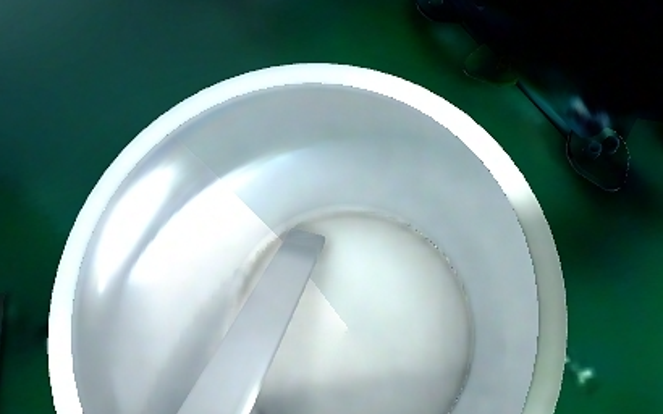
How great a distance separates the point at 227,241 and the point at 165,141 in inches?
5.06

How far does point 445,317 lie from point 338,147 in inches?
6.45

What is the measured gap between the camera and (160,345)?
1.038 ft

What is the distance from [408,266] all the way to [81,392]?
0.25 metres

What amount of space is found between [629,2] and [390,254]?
261 mm

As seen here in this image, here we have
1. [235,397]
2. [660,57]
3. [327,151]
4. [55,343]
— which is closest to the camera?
[55,343]

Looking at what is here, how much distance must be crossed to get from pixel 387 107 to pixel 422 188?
0.08 m

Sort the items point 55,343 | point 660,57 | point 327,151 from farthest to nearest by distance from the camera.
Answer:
point 660,57, point 327,151, point 55,343

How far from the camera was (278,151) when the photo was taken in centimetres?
32.5

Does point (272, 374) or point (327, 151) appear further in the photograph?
point (272, 374)

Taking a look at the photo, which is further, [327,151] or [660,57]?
[660,57]

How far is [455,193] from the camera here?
29.4 cm

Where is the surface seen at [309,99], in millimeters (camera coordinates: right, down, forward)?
(-11, -55, 273)

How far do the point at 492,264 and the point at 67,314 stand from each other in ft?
0.69

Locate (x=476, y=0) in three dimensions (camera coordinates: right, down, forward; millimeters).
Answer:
(120, -171, 445)

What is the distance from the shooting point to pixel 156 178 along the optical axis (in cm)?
27.9

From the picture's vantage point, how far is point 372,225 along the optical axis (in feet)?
1.43

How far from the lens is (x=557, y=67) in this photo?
1.373 ft

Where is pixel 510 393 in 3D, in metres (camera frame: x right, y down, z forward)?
(0.075, 0.078, 0.234)

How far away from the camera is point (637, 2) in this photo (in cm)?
40.3

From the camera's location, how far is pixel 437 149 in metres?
0.27

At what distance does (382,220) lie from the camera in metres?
0.44

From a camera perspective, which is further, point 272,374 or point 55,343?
point 272,374
